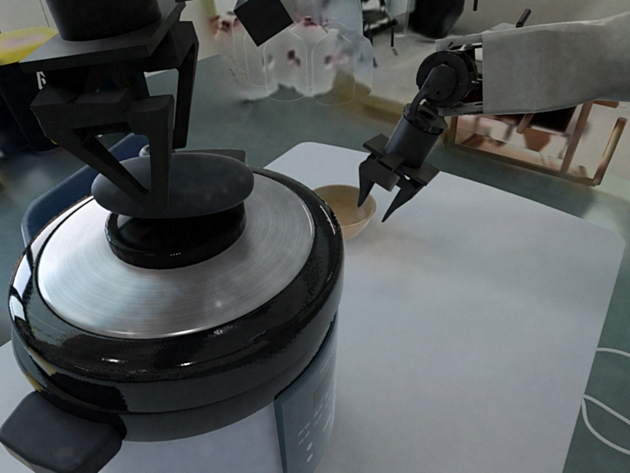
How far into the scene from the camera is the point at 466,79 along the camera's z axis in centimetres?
57.3

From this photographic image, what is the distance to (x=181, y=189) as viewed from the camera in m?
0.319

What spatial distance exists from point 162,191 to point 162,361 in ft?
0.332

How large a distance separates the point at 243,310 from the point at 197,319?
28mm

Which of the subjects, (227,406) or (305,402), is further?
(305,402)

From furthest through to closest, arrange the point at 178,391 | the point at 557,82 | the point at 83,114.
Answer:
the point at 557,82 > the point at 178,391 > the point at 83,114

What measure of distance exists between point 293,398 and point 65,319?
16.3 cm

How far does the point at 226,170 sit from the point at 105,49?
11.1 centimetres

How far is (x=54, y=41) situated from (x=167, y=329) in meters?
0.174

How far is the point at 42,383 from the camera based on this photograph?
320mm

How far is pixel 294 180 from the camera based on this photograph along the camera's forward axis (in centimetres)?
43.8

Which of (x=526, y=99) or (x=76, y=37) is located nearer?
(x=76, y=37)

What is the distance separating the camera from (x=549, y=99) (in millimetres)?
538

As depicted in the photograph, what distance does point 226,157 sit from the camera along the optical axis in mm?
346

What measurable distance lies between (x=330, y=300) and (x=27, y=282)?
0.688 ft

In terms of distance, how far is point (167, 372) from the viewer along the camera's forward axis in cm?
28.2

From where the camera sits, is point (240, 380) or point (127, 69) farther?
point (127, 69)

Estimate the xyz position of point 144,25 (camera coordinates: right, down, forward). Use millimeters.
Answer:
(-93, -115, 265)

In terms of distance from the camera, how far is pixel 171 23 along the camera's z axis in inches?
11.22

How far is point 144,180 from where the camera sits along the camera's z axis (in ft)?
1.055

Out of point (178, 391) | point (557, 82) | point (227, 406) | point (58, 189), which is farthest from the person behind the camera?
point (58, 189)

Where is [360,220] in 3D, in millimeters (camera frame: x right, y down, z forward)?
(73, -25, 782)

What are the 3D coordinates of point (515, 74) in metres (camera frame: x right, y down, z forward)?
(0.224, -0.181, 0.545)
